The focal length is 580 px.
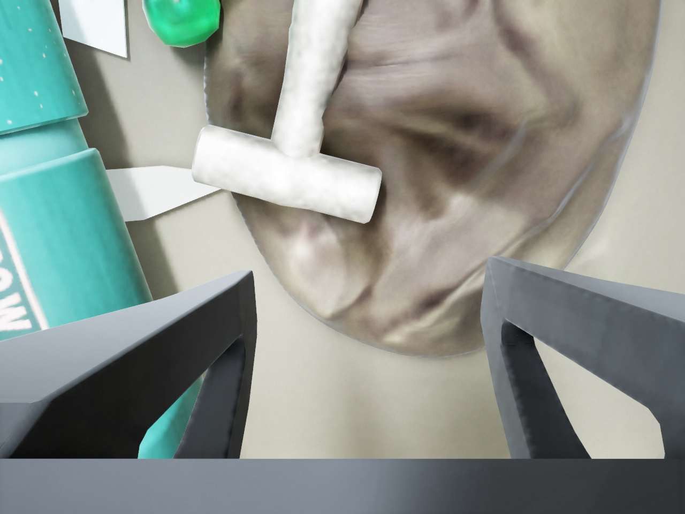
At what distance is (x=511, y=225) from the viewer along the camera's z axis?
0.690 feet

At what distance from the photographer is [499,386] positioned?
104 millimetres

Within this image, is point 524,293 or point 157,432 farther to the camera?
point 157,432

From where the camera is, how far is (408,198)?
0.676 feet

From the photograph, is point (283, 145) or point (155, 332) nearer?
point (155, 332)

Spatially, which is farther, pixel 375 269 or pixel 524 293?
pixel 375 269

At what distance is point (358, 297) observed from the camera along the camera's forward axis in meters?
0.23

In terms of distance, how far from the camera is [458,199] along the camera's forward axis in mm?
204

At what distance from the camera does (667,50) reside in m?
0.23

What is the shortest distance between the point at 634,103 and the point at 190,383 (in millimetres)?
204

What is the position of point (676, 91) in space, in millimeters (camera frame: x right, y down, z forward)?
(137, -68, 238)

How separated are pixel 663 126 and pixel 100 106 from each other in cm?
22.6

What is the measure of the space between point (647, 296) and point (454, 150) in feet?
0.45

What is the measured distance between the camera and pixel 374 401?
270 mm

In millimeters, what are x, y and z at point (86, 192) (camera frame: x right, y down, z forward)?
(-84, -21, 190)

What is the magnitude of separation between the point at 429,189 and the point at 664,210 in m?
0.12

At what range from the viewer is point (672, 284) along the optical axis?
262 millimetres

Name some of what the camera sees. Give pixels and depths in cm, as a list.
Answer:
- hammer [272,175]: 19.1 cm
